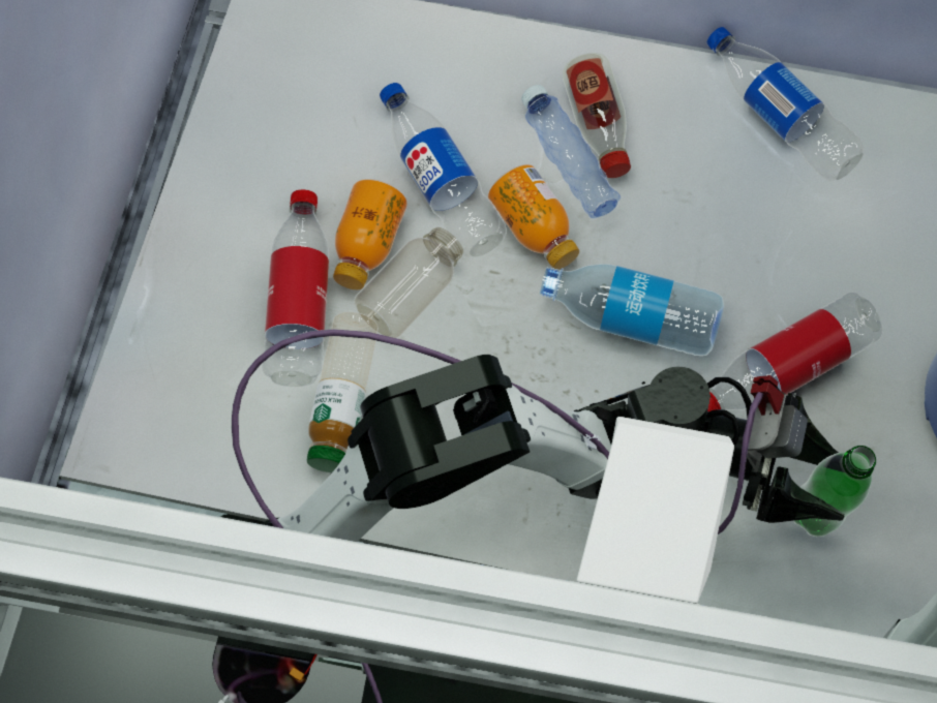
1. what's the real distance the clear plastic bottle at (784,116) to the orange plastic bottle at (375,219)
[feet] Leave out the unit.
1.6
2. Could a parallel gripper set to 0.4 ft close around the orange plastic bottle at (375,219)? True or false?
True.
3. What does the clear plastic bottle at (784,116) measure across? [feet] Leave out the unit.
0.2
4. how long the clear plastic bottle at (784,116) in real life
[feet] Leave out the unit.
0.7
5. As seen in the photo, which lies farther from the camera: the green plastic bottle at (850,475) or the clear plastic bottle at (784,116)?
clear plastic bottle
